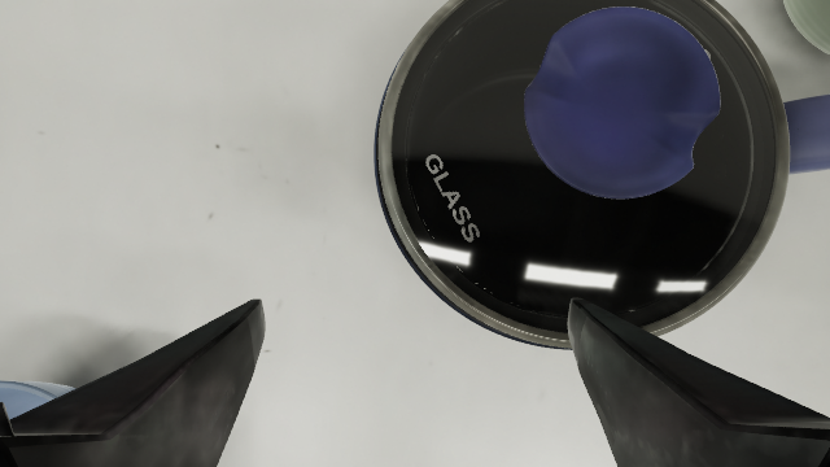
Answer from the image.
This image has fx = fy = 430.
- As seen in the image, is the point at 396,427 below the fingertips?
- yes
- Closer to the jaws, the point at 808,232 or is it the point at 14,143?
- the point at 808,232
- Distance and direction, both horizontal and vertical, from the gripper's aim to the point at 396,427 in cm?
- left: 1.1 cm, down: 14.3 cm
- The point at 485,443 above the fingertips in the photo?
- no
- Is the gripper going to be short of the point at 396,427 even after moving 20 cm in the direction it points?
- no
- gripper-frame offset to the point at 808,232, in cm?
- right: 23.9 cm, down: 3.2 cm, forward: 13.0 cm
